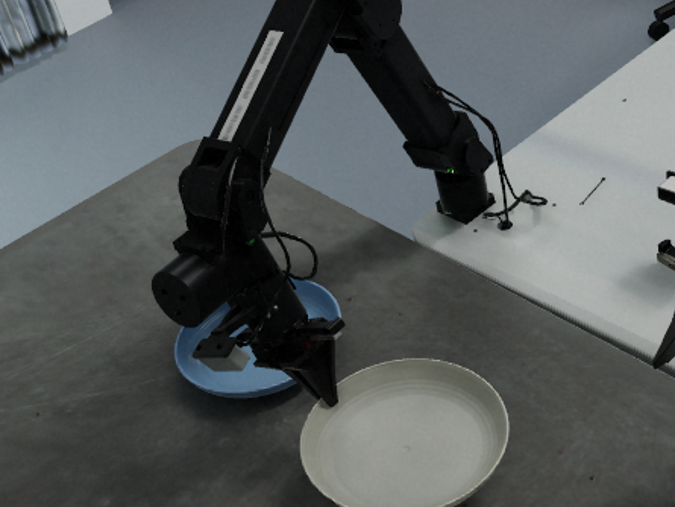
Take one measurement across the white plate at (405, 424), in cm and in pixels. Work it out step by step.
Actual size ≈ 19.6 cm
Edges: (300, 439), (507, 439)
Apparent size = 507 - 300 = 207 px
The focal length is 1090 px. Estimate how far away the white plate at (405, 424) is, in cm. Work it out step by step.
Distance = focal length · actual size / apparent size = 1090 · 19.6 / 207 = 103.2 cm
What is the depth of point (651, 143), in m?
1.403
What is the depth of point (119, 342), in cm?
133.8
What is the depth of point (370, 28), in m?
1.082
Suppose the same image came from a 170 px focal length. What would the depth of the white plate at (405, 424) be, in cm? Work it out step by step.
Distance = focal length · actual size / apparent size = 170 · 19.6 / 207 = 16.1 cm
